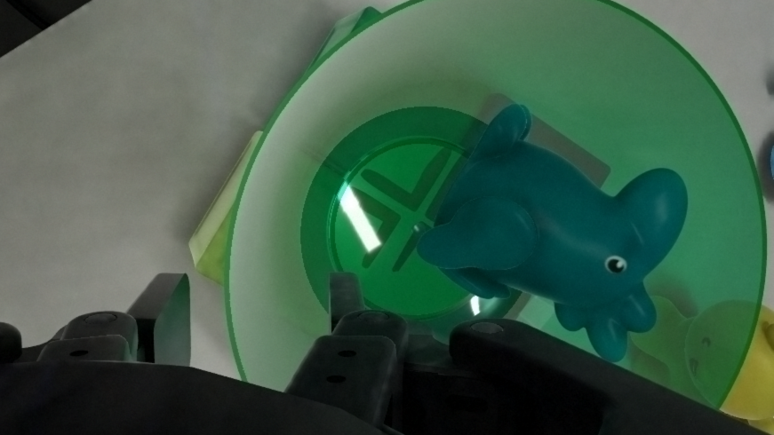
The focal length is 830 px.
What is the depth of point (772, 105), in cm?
38.3
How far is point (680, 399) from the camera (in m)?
0.104
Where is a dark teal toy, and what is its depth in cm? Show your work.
Position in the image: (540, 233)
Edge pixels: (457, 175), (652, 271)
Size in pixels = sqrt((652 - 457)^2 + (271 - 175)^2) = 217 px
Physical size ≈ 6.5 cm
Distance from the camera = focal length * physical size / size in pixels = 830 * 6.5 / 217 = 24.9 cm
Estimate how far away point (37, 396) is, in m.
0.045
